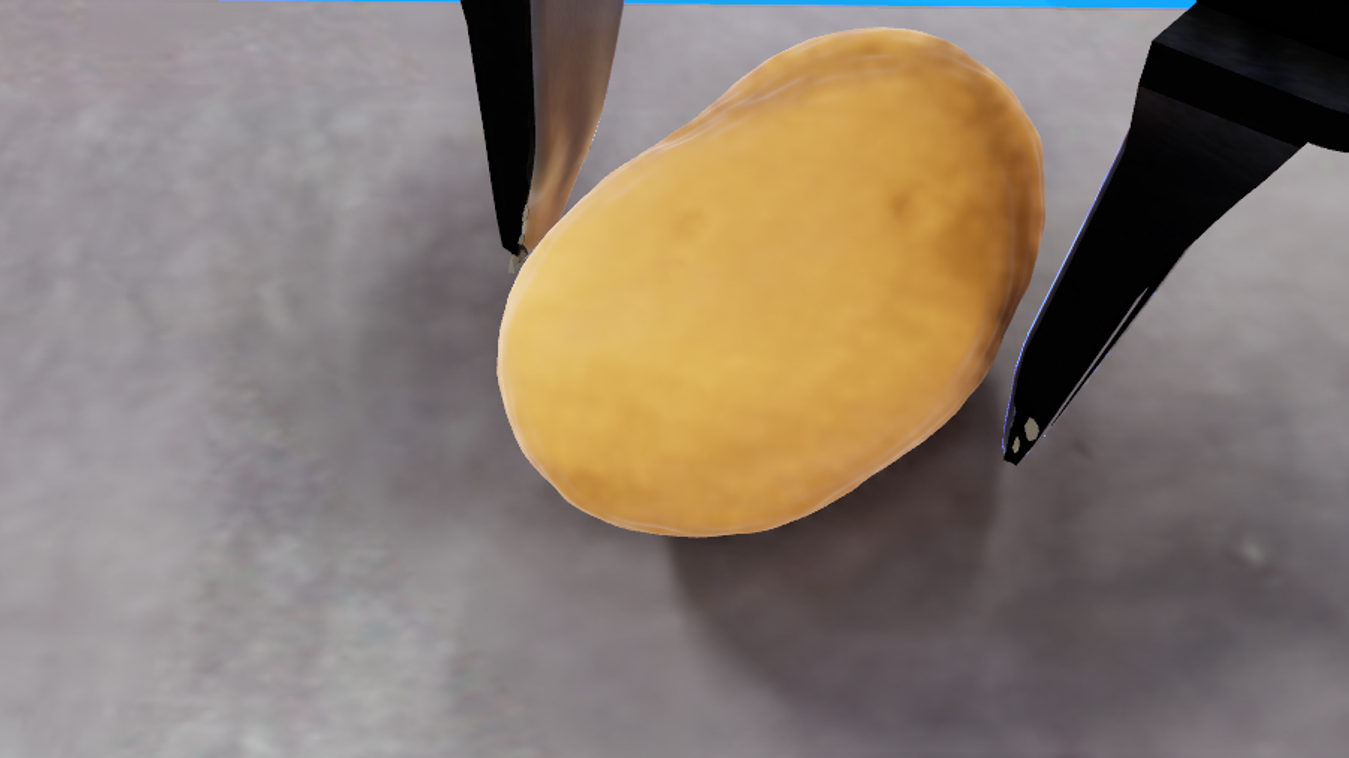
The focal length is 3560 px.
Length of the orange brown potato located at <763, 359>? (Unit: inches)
around 3.4 inches

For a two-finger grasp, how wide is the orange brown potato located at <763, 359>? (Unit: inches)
around 2.1 inches

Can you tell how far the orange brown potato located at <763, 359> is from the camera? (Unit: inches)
around 18.1 inches

